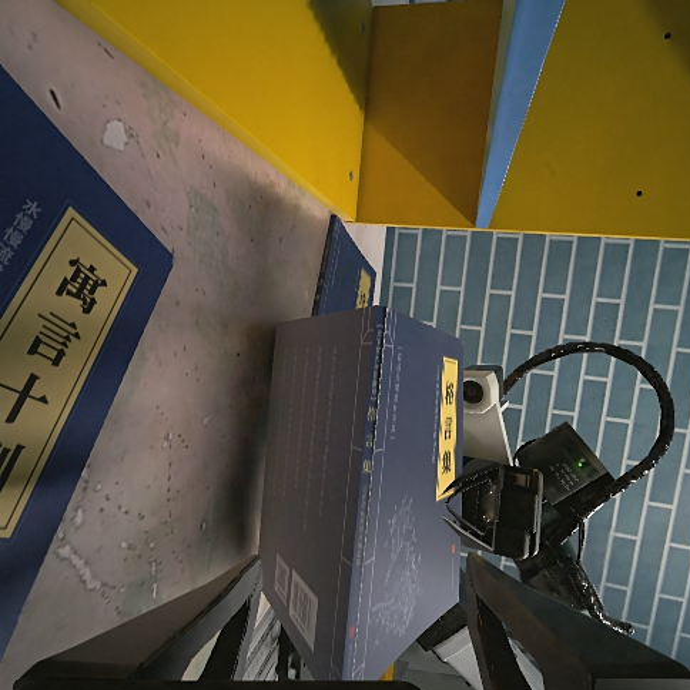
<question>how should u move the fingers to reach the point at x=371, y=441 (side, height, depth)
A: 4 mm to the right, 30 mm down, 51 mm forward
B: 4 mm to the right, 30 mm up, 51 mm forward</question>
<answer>B</answer>
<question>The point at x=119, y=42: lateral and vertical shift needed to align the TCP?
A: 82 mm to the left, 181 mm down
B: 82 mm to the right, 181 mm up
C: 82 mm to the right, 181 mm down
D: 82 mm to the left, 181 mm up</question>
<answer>D</answer>
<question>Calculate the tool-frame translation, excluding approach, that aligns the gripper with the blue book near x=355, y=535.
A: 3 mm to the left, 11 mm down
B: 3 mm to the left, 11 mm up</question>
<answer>A</answer>
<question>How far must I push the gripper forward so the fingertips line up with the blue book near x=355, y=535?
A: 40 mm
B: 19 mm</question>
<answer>A</answer>
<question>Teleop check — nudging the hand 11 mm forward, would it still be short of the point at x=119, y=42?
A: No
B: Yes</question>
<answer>B</answer>
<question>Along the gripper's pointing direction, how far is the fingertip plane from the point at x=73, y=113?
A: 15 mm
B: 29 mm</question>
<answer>A</answer>
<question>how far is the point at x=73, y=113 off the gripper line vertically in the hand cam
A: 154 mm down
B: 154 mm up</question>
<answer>B</answer>
